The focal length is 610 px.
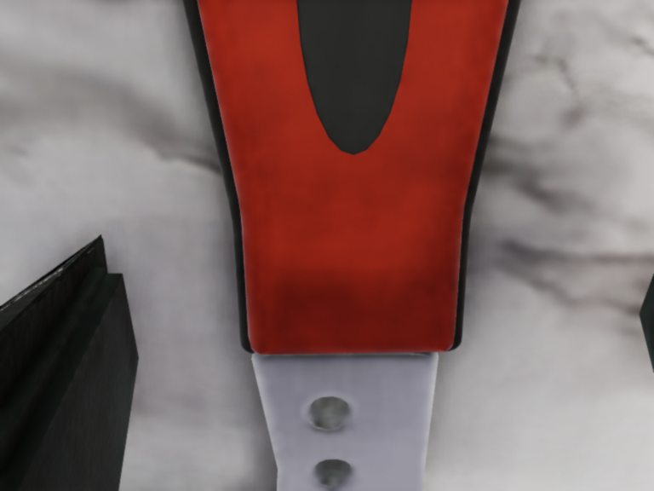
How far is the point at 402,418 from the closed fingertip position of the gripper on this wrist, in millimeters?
16

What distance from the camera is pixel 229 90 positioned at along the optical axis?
0.058 meters

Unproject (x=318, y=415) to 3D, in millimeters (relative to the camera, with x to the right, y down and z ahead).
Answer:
(-1, 25, 91)

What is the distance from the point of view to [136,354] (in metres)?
0.075

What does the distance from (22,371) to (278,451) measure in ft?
0.160

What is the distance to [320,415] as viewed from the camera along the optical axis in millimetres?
92

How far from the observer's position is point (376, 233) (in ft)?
0.220

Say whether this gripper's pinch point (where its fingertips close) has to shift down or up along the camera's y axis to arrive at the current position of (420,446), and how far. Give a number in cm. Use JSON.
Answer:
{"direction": "down", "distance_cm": 1.9}

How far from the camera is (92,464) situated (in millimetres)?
61

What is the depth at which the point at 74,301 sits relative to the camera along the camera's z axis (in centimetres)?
6.4

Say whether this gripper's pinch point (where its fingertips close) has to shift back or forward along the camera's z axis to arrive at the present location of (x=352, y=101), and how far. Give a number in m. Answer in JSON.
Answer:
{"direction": "back", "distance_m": 0.023}

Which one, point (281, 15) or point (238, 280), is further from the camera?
point (238, 280)

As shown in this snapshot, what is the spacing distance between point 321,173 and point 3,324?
0.105ft

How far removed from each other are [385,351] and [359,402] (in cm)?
1.4

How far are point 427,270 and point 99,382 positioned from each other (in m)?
0.037

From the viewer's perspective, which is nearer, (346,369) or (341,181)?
(341,181)

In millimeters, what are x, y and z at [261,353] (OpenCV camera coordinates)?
(-8, 14, 78)

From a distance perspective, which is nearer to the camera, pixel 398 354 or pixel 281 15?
pixel 281 15

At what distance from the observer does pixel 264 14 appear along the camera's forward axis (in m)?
0.054

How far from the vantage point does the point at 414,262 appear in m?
0.069

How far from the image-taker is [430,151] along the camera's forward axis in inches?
2.41

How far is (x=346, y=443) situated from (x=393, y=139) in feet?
0.170

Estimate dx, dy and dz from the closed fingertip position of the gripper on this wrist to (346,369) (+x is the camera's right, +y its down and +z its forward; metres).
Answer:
(-0.006, 0.005, 0.003)

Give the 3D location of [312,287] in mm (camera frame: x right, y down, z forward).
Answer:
(-2, 5, 71)
